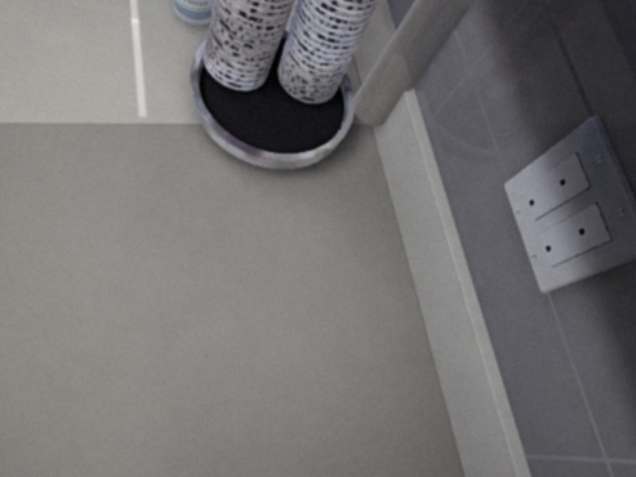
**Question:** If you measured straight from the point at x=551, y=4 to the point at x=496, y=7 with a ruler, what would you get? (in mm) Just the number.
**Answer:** 74

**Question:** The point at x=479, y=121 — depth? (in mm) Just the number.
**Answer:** 515

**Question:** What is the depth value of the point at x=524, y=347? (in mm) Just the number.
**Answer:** 471

